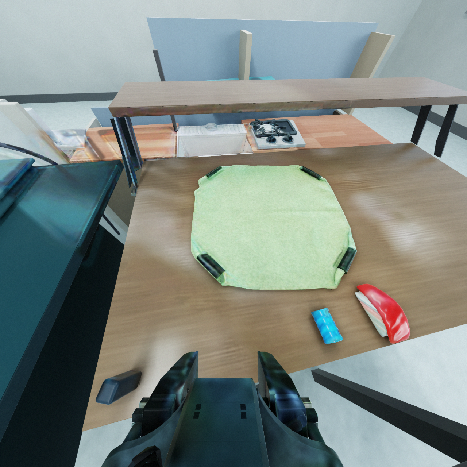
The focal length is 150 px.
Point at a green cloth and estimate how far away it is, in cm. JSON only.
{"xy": [255, 207], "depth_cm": 31.7}
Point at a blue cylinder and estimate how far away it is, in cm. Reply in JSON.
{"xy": [325, 323], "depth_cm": 18.9}
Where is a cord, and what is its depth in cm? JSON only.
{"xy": [49, 161], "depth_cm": 36.6}
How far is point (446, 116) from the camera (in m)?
0.41
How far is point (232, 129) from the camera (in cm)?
71.5
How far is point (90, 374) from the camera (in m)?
0.32
